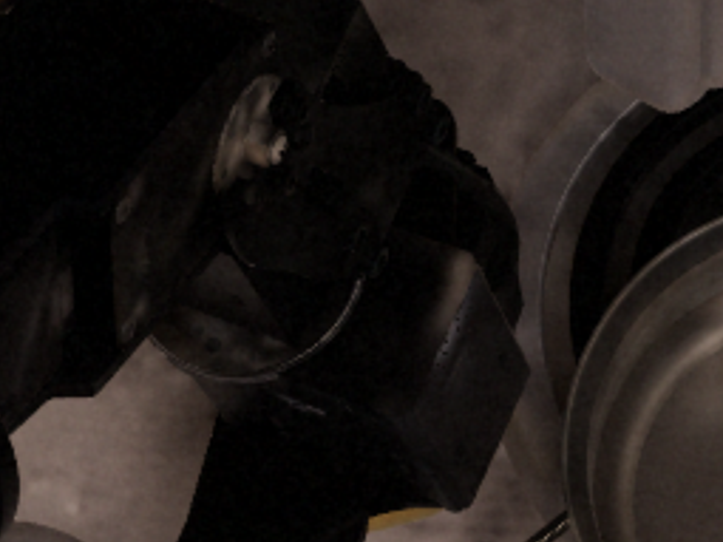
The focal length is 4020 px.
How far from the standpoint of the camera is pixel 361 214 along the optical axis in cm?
60.6

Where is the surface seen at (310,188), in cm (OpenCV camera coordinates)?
(-0.8, -1.2, 60.3)

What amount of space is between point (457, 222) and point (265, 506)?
63mm

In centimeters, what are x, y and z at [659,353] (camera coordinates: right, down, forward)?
(5.5, 1.5, 73.8)

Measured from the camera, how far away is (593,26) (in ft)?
1.52

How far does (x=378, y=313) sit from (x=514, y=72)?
0.17 metres

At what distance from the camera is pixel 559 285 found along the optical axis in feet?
2.50

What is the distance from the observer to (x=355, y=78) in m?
0.61

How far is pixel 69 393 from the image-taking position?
0.55m

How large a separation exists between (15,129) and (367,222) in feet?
0.25

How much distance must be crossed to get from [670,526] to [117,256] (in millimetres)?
211

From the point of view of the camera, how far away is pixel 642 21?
0.45 m

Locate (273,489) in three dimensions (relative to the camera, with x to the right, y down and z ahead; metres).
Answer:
(-0.015, 0.036, 0.664)

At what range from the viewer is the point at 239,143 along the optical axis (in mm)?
565

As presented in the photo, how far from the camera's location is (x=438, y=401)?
62.7 cm

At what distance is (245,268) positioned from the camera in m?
0.59
